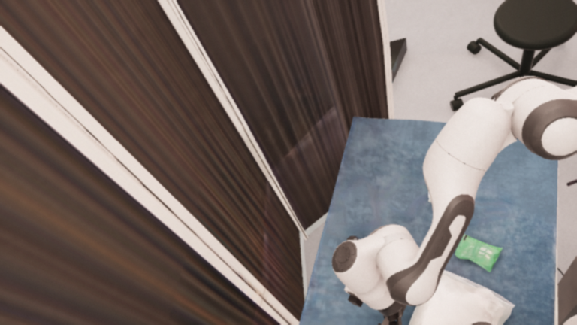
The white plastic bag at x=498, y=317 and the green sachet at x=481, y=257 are 0.159 m apart.
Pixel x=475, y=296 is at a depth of 1.138 m.
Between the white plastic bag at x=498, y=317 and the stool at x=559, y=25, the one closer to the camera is the white plastic bag.
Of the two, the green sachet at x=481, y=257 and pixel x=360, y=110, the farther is pixel x=360, y=110.
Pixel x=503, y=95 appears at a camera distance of 0.883 m.
